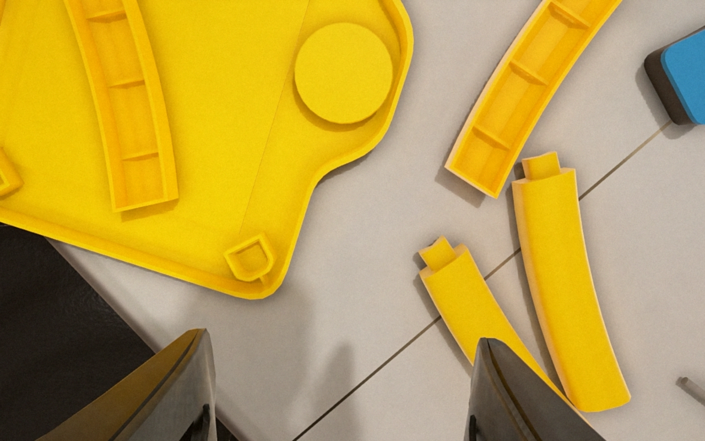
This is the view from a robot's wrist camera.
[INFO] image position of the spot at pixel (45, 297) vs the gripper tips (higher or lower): higher
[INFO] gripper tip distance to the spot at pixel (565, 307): 5 in
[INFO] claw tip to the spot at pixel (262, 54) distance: 6 in
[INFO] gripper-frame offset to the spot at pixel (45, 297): left: 9 in, down: 8 in, forward: 10 in
